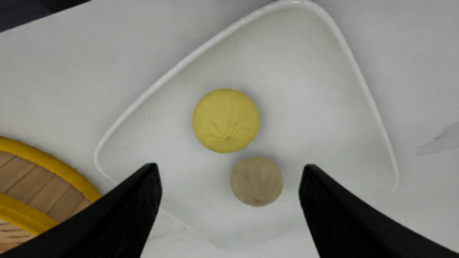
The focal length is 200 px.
7 cm forward along the gripper axis — would that still leave it short of the yellow steamed bun at [229, 124]? True or false? -> false
3 cm forward along the gripper axis — would that still leave it short of the steamed bun at [255, 192]? True or false? -> true
10 cm forward along the gripper axis — would that still leave it short of point [138, 134]? True or false? -> false
4.6 cm forward along the gripper axis — would that still leave it short of point [0, 72]? True or false? -> true
10 cm forward along the gripper axis — would that still leave it short of point [369, 17]? True or false? -> false
How far left or right should I steer the arm to line up with the steamed bun at [255, 192]? -> right by 2 cm
Is point [0, 72] on the left or right of the gripper as seen in the photo? -> left
